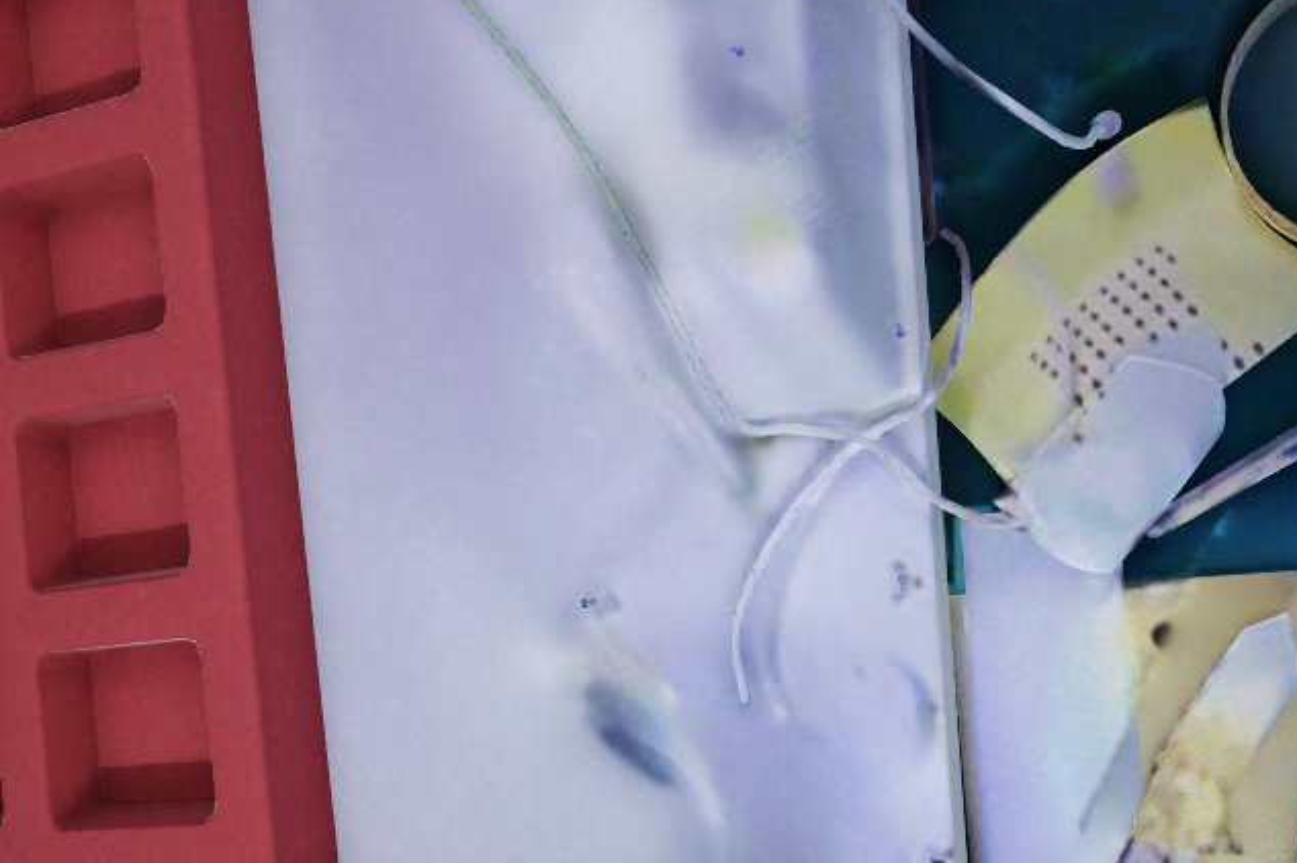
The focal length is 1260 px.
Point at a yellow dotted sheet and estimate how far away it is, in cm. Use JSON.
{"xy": [1056, 295], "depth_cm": 39.1}
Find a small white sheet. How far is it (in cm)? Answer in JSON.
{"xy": [1136, 459], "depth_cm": 38.9}
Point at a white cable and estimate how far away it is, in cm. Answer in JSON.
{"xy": [702, 371], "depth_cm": 35.1}
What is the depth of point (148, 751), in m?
0.404
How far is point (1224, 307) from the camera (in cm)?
38.5
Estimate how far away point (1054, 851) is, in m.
0.397
